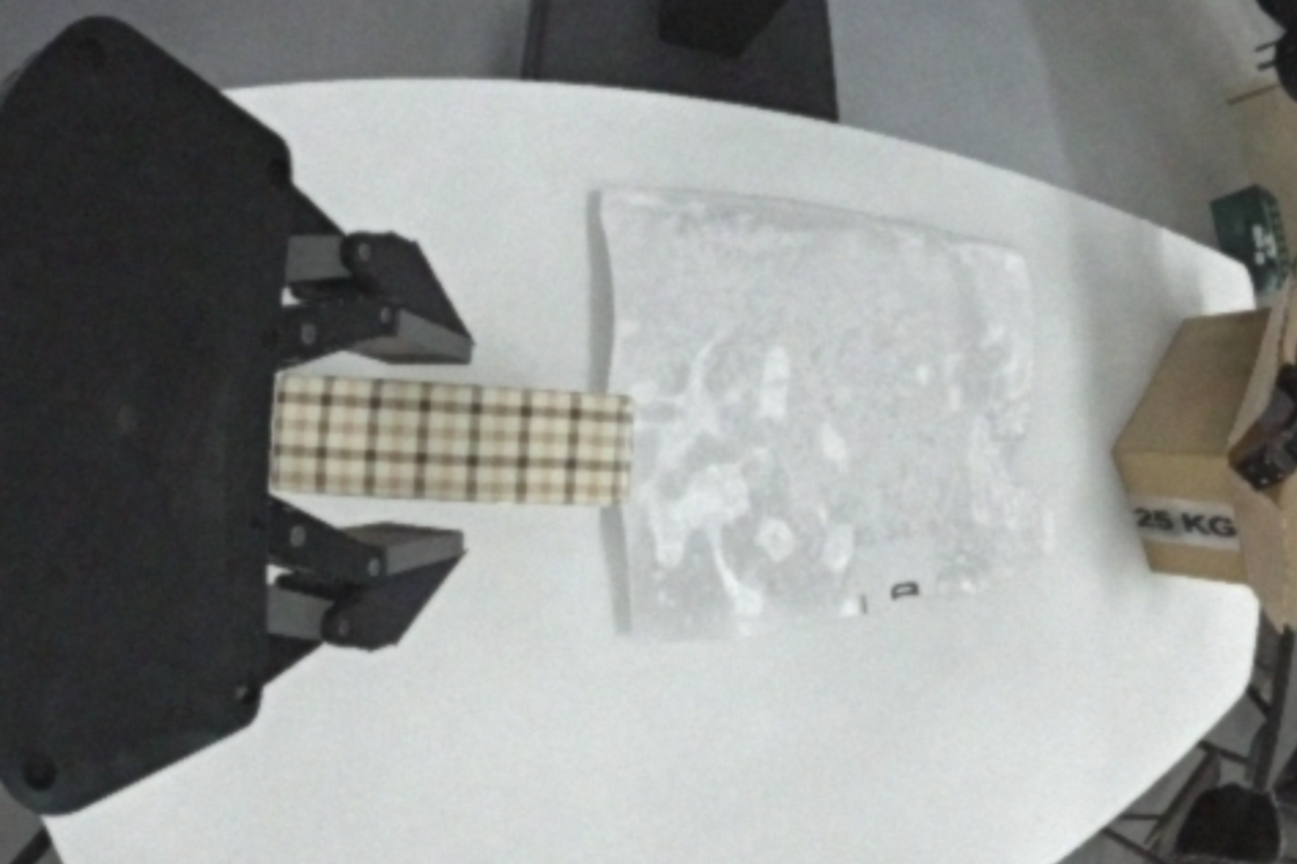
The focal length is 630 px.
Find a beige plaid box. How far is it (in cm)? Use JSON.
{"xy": [475, 423], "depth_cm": 15.8}
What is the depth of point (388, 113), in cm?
23.7
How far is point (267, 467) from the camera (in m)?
0.069
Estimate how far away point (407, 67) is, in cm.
94.1
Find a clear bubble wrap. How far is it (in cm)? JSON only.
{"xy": [837, 495], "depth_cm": 30.4}
